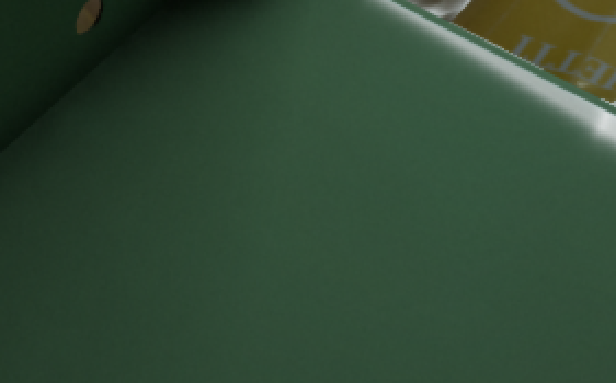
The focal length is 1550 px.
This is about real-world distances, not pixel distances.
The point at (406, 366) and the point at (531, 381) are 0.014 m apart.
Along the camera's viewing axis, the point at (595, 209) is 0.193 m out.
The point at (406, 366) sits 0.176 m from the camera.
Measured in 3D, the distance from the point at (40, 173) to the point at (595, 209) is 0.069 m.
